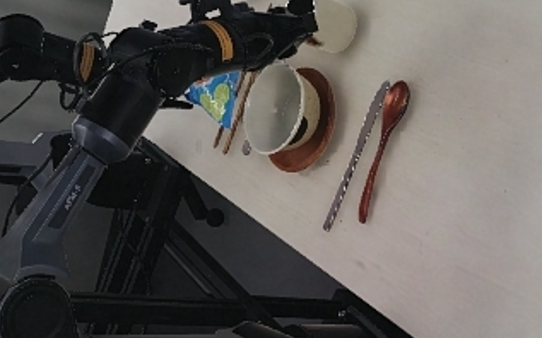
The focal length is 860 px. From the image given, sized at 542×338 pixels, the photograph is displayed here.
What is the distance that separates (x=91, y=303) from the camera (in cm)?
112.3

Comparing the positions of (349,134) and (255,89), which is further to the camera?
(255,89)

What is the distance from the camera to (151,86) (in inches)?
31.04

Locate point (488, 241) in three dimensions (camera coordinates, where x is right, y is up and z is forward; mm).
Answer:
(236, -79, 921)

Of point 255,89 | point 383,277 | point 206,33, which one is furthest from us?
point 255,89

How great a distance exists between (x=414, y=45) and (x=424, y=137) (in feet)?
0.40

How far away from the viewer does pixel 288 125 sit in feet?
3.92

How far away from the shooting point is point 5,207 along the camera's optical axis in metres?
2.83

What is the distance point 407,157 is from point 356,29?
0.21m

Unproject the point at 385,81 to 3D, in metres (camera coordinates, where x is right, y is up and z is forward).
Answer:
(0.145, 0.112, 1.079)

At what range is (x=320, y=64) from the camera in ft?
3.89

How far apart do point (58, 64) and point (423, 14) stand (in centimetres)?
45.6

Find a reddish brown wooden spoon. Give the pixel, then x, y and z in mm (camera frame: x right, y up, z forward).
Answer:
[400, 94], at (160, 92, 1049)

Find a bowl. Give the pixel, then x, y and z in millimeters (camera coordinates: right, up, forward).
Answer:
(274, 120), at (5, 68, 1205)

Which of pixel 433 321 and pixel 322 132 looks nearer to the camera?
pixel 433 321

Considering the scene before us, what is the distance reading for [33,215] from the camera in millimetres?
755

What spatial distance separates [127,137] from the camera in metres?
0.78

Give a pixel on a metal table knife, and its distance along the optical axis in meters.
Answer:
[371, 113], 1.089 meters

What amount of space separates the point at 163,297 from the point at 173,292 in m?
0.21

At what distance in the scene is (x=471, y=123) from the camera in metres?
0.96
